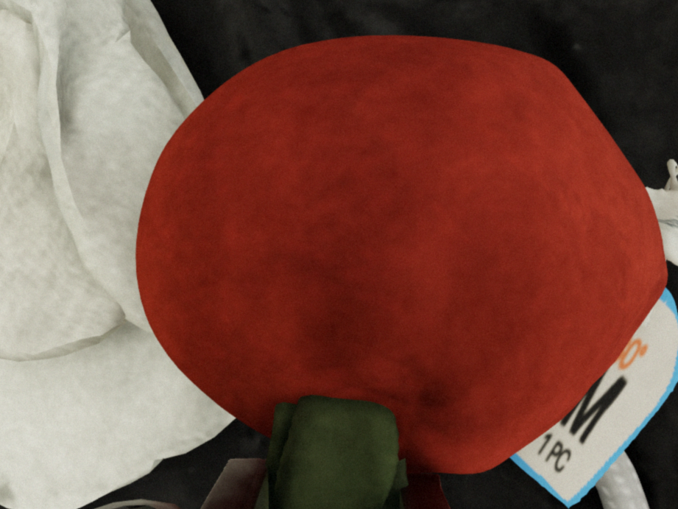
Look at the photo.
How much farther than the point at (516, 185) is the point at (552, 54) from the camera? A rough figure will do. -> around 14 cm
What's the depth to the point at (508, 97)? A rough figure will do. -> around 9 cm
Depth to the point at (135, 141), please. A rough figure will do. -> around 16 cm
